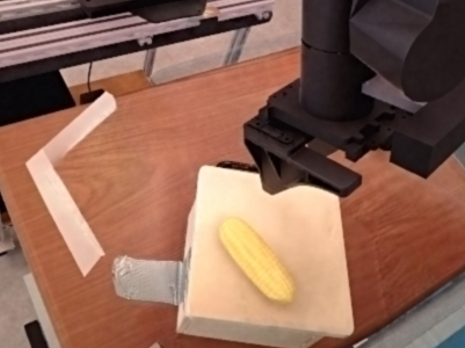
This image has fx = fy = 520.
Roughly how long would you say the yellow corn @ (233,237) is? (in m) ~0.09 meters
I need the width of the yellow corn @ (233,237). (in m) ~0.03 meters
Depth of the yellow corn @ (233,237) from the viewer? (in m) ~0.46 meters
